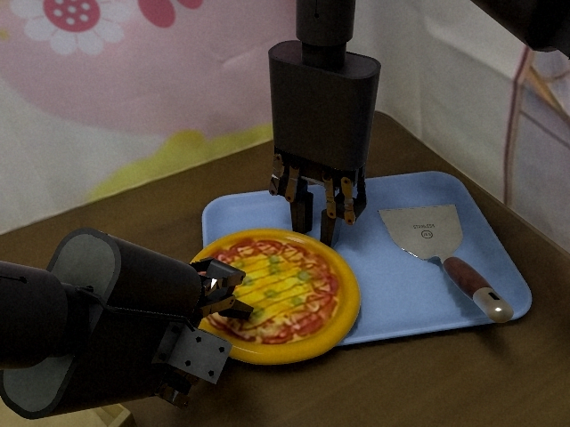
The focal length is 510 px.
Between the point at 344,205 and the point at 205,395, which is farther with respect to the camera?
the point at 344,205

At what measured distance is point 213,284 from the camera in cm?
35.9

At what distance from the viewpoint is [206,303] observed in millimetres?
364

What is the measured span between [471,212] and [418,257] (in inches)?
3.71

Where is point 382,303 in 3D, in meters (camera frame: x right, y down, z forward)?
(0.097, 0.090, 0.504)

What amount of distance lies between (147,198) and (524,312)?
1.441 ft

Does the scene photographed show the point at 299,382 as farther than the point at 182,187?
No

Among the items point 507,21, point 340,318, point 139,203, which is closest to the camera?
point 507,21

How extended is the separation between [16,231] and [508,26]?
1.829 feet

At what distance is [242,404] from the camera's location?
0.435 meters

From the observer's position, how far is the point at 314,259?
1.739 ft

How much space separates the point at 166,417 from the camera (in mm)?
428

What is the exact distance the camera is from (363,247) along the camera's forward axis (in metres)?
0.559

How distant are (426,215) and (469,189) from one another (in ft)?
0.276

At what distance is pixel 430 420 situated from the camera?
0.421 meters

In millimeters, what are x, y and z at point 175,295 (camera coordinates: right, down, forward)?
(-67, 50, 310)

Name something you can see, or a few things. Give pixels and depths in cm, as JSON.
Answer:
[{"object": "silver spatula", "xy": [425, 237], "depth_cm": 56.5}]

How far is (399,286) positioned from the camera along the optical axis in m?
0.519
